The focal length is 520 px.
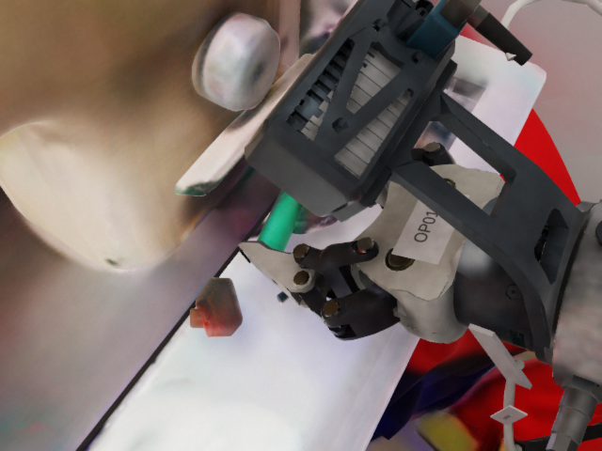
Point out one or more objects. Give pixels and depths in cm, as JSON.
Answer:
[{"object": "round dial", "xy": [219, 62], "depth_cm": 23.1}]

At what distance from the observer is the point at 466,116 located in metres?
0.158

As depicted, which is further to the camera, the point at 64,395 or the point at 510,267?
the point at 64,395

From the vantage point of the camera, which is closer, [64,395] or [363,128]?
[363,128]

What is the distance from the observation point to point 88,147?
21.8 centimetres

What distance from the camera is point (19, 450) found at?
24.6 cm

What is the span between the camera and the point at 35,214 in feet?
0.973

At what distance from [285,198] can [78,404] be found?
0.151m

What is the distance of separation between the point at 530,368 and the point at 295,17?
87.0cm

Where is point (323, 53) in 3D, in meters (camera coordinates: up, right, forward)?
(0.048, 0.006, 0.143)

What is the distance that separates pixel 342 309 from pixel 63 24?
5.80 inches

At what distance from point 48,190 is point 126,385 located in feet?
0.346

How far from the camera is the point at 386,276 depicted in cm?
21.2

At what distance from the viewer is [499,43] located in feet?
0.452

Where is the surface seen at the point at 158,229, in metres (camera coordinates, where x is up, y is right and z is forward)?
(-0.002, -0.079, 0.285)

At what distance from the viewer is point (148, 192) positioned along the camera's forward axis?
0.851 feet

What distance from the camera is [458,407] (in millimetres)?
990

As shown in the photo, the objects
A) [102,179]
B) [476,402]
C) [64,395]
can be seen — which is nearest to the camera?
[102,179]
